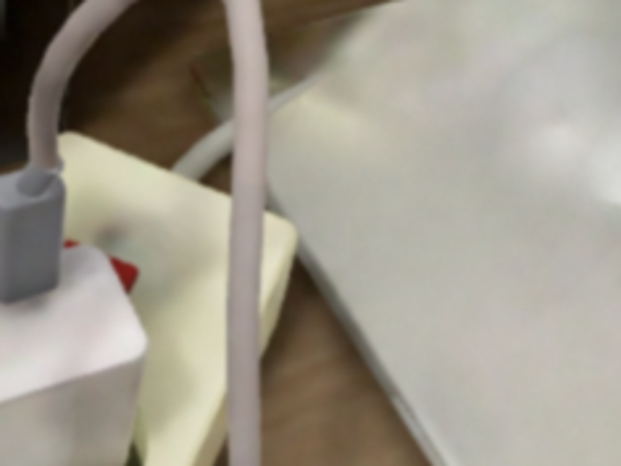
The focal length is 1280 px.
> In terms of distance from the camera, does the short white charger @ x=30, y=351 exceed the pale lilac cord @ x=246, y=201? Answer yes or no.
Yes.
> For point x=438, y=248 and point x=238, y=433, whose distance to the camera is larger?
point x=438, y=248
> Which of point x=214, y=201 and point x=464, y=75 is the camera farther from?
point x=464, y=75
> Please tell me the depth of point x=435, y=75 as seen from the camera. Report lengths in metres.
0.346
> what depth is point x=296, y=443 at
Report lengths in metres.
0.286
